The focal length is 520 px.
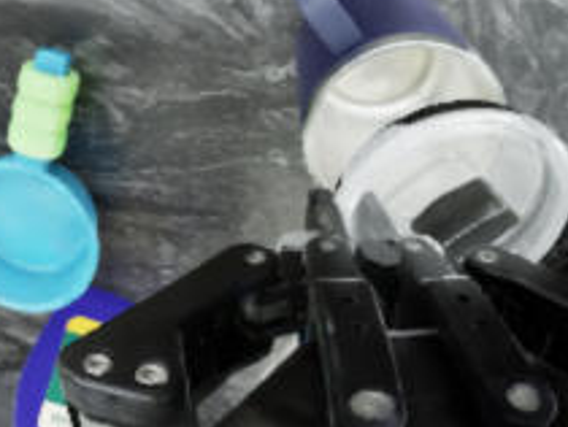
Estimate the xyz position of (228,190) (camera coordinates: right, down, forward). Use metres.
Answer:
(-0.038, -0.016, 0.359)

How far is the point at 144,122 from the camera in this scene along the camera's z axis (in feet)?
1.053

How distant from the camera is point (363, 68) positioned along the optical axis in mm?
276

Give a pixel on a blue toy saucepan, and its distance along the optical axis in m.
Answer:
(4, 214), 0.347 m

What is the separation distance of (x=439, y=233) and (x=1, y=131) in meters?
0.293

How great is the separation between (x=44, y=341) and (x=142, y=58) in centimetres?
23.5

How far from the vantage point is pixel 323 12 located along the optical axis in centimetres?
18.7

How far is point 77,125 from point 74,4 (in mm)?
85

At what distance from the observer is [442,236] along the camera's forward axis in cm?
18.4

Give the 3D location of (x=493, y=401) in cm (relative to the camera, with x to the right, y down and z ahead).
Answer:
(3.4, 3.0, 7.5)

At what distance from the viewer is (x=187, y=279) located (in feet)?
0.359

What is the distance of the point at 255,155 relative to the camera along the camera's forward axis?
340mm

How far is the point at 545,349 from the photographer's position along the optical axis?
11.7 centimetres

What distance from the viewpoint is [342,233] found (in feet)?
0.458
